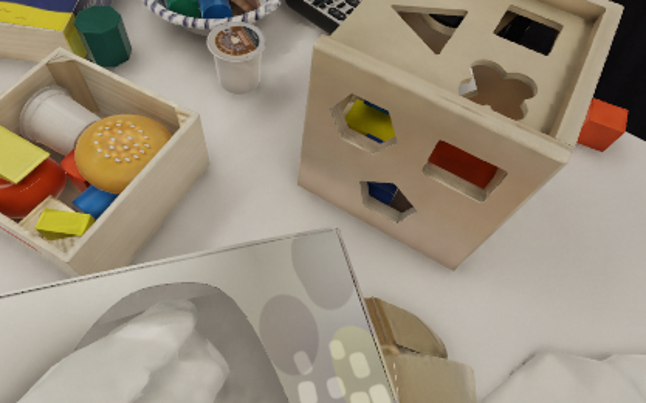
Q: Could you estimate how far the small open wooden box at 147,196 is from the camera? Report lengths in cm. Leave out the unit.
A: 28.3
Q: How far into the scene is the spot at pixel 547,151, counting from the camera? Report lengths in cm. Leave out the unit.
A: 21.0
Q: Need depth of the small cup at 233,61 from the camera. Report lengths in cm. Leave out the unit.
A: 35.2
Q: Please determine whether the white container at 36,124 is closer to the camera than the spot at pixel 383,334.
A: no
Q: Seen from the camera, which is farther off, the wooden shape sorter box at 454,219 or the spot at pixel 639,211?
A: spot at pixel 639,211
